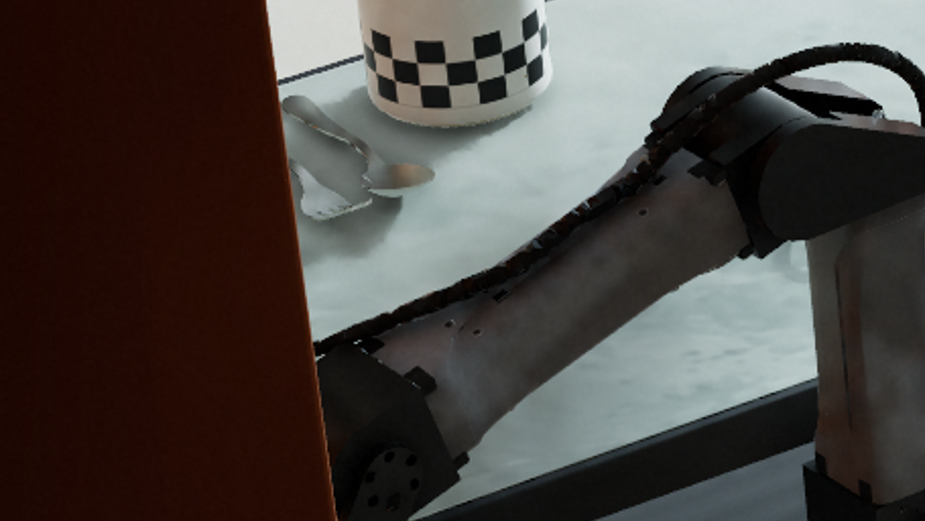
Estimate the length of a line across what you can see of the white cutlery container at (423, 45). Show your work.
Physical span: about 10.9 cm
Opposite edges: (360, 27), (544, 7)
Span in pixels = sqrt((544 - 360)^2 + (27 - 7)^2) = 185 px
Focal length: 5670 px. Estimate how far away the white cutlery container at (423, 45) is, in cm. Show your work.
Depth = focal length * physical span / span in pixels = 5670 * 10.9 / 185 = 334.1 cm
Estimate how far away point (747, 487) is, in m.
3.573
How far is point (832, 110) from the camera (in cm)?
294.4
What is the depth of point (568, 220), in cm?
280.9
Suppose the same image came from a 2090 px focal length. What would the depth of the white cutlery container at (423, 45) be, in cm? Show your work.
Depth = focal length * physical span / span in pixels = 2090 * 10.9 / 185 = 123.1 cm
